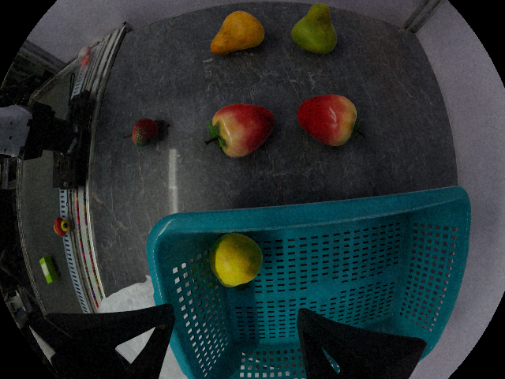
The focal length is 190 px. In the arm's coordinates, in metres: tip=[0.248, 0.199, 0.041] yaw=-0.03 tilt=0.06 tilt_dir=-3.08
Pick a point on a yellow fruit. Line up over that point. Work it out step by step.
Yellow fruit: pixel (241, 252)
Going straight down, the gripper lands at: (246, 269)
Error right in the image ~ -0.007 m
Error up in the image ~ 0.017 m
Image right, in the arm's axes = (cos(yaw), sin(yaw)) = (cos(-0.03), sin(-0.03)) = (1.000, -0.030)
Image up, in the arm's axes = (-sin(yaw), cos(yaw)) = (0.030, 1.000)
Move = error right * image right + error up * image up = -0.007 * (1.000, -0.030) + 0.017 * (0.030, 1.000) = (-0.006, 0.017) m
Target = tip + move = (0.248, 0.199) + (-0.006, 0.017) = (0.242, 0.216) m
Length of the move = sqrt((-0.006)**2 + 0.017**2) = 0.018 m
Lined up before moving (within 0.02 m)? 0.018 < 0.02, so yes
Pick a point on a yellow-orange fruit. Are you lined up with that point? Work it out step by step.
Yellow-orange fruit: pixel (241, 22)
Going straight down, the gripper lands at: (246, 269)
Error right in the image ~ -0.011 m
Error up in the image ~ 0.301 m
Image right, in the arm's axes = (cos(yaw), sin(yaw)) = (cos(-0.03), sin(-0.03)) = (1.000, -0.030)
Image up, in the arm's axes = (-sin(yaw), cos(yaw)) = (0.030, 1.000)
Move = error right * image right + error up * image up = -0.011 * (1.000, -0.030) + 0.301 * (0.030, 1.000) = (-0.002, 0.301) m
Target = tip + move = (0.248, 0.199) + (-0.002, 0.301) = (0.246, 0.500) m
Length of the move = sqrt((-0.002)**2 + 0.301**2) = 0.301 m
Lined up (within 0.02 m)? 0.301 >= 0.02, so no
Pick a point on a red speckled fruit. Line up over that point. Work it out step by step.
Red speckled fruit: pixel (147, 126)
Going straight down, the gripper lands at: (246, 269)
Error right in the image ~ -0.137 m
Error up in the image ~ 0.162 m
Image right, in the arm's axes = (cos(yaw), sin(yaw)) = (cos(-0.03), sin(-0.03)) = (1.000, -0.030)
Image up, in the arm's axes = (-sin(yaw), cos(yaw)) = (0.030, 1.000)
Move = error right * image right + error up * image up = -0.137 * (1.000, -0.030) + 0.162 * (0.030, 1.000) = (-0.132, 0.166) m
Target = tip + move = (0.248, 0.199) + (-0.132, 0.166) = (0.116, 0.365) m
Length of the move = sqrt((-0.132)**2 + 0.166**2) = 0.212 m
Lined up before moving (within 0.02 m)? 0.212 >= 0.02, so no
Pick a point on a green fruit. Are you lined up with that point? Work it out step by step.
Green fruit: pixel (314, 39)
Going straight down, the gripper lands at: (246, 269)
Error right in the image ~ 0.091 m
Error up in the image ~ 0.292 m
Image right, in the arm's axes = (cos(yaw), sin(yaw)) = (cos(-0.03), sin(-0.03)) = (1.000, -0.030)
Image up, in the arm's axes = (-sin(yaw), cos(yaw)) = (0.030, 1.000)
Move = error right * image right + error up * image up = 0.091 * (1.000, -0.030) + 0.292 * (0.030, 1.000) = (0.100, 0.289) m
Target = tip + move = (0.248, 0.199) + (0.100, 0.289) = (0.348, 0.488) m
Length of the move = sqrt(0.100**2 + 0.289**2) = 0.306 m
Lined up (within 0.02 m)? 0.306 >= 0.02, so no
